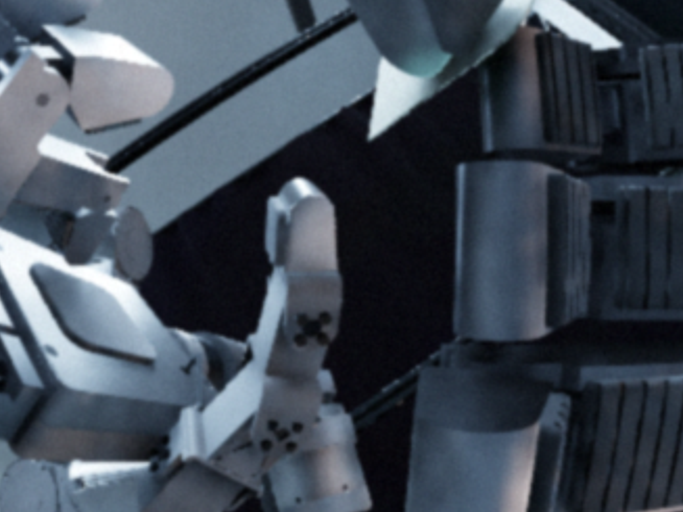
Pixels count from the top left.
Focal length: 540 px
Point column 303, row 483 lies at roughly 0.34 metres from the camera.
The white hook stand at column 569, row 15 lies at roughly 0.32 metres from the camera.
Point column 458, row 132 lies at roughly 1.83 metres from the camera.
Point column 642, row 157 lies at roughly 0.09 metres from the camera.
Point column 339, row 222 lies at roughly 1.74 metres from the camera.
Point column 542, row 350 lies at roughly 0.08 metres from the camera.
